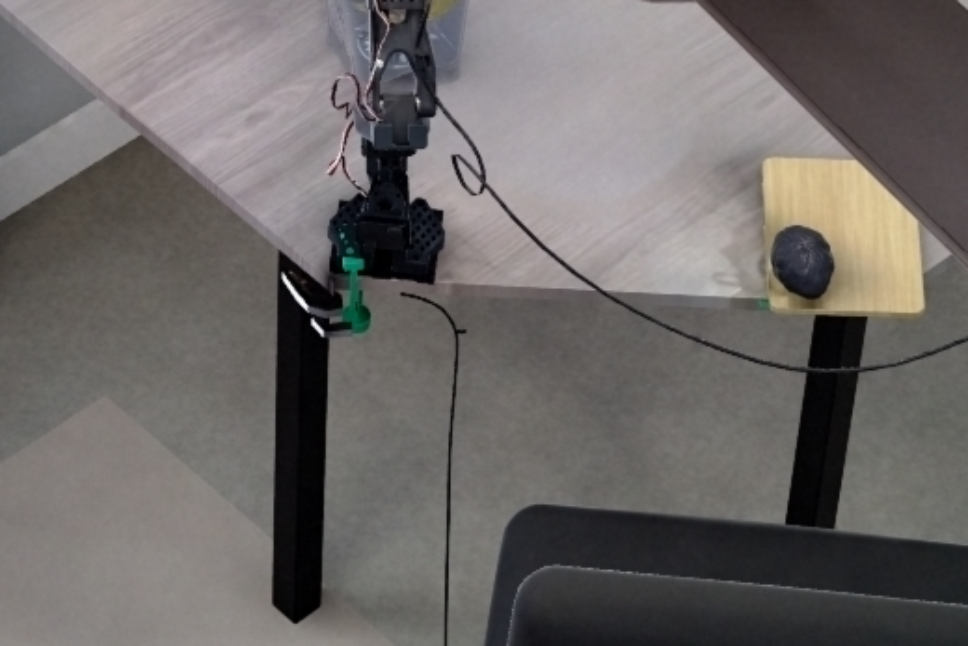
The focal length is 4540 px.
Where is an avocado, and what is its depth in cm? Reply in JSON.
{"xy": [812, 259], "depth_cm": 430.3}
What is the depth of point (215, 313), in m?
5.260
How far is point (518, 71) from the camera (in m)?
4.529
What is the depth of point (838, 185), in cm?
443.8
